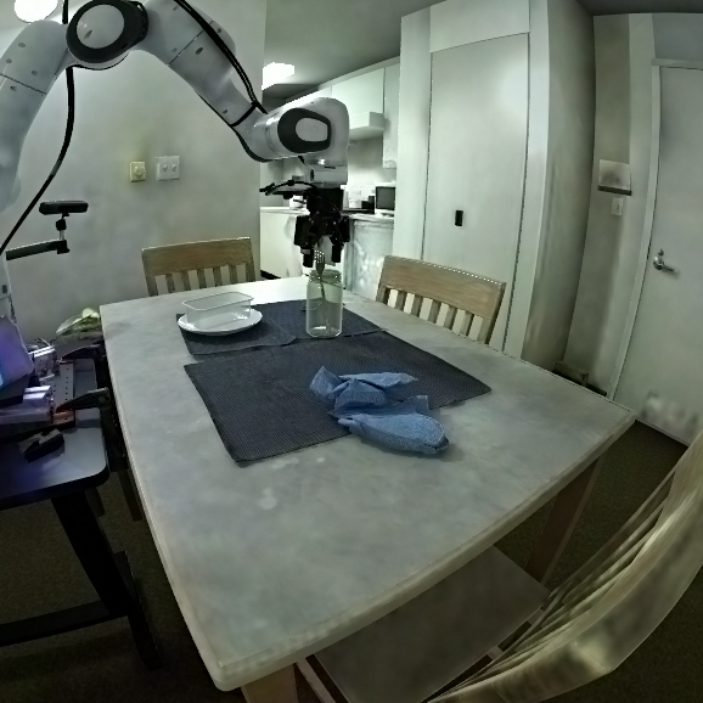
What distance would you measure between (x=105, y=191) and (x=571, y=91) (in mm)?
2452

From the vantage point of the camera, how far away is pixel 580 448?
525mm

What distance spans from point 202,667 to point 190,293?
1.098 metres

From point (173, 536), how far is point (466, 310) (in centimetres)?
88.5

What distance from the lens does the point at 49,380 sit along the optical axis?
0.663 m

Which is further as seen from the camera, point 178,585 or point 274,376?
point 274,376

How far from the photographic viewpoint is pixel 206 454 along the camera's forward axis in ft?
1.593

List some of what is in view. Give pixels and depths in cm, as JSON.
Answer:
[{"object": "blue cloth", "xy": [408, 432], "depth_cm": 51.6}, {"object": "clear glass jar", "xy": [326, 302], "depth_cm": 85.8}, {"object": "wooden chair", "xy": [701, 496], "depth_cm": 22.8}]

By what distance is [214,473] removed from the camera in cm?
45.2

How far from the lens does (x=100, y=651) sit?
2.525 feet

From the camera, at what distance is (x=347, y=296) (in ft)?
4.130

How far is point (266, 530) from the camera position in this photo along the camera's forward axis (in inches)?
14.75

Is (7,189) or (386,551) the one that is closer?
(386,551)

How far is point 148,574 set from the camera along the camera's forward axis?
106.0 centimetres

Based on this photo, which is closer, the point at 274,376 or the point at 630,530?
the point at 630,530

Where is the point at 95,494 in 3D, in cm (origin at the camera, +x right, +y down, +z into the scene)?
(-45.6, 25.0, 61.3)

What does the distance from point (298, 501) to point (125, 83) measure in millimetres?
2098

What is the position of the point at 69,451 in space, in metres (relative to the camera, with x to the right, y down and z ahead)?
(-0.402, 0.139, 0.488)
